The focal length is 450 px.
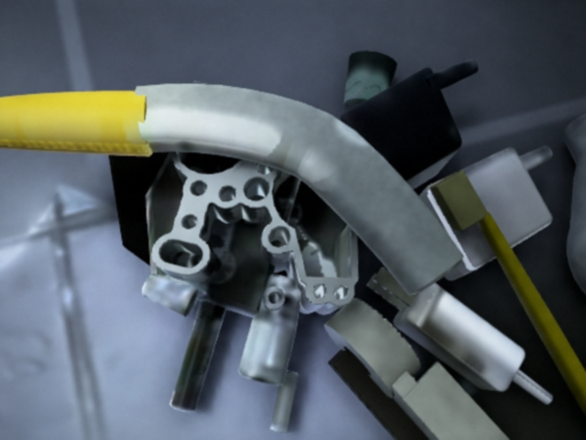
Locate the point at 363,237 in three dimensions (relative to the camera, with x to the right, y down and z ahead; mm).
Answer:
(22, 5, 137)

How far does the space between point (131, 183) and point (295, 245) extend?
0.253ft

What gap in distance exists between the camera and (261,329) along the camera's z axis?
0.15m

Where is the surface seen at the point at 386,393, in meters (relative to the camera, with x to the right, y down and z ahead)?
(0.032, 0.059, 0.151)

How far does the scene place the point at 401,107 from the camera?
0.17m

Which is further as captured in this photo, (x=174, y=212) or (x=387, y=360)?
(x=174, y=212)

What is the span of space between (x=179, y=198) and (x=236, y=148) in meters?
0.04

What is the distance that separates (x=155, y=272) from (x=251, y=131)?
0.197 ft

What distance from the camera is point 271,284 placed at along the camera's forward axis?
15.5cm

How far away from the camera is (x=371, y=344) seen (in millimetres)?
138

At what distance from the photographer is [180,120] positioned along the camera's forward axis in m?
0.13

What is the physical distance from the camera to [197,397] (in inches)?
6.07

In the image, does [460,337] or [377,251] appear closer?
[377,251]

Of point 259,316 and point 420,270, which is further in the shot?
point 259,316

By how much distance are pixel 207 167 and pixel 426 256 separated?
85 mm

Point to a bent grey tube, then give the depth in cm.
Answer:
[245, 126], 13.7 cm

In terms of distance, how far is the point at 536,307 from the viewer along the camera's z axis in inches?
6.02

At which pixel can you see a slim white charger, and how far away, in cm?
[424, 315], 15.6 cm

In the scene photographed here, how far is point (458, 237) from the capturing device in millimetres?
162
